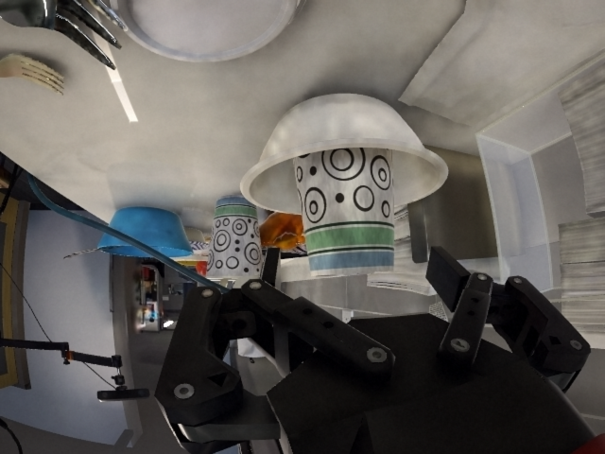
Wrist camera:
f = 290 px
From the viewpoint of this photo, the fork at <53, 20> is 0.080 m away.
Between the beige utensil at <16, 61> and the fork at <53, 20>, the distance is 0.050 m.
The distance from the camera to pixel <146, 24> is 0.094 m.
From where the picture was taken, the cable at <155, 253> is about 0.291 m away.
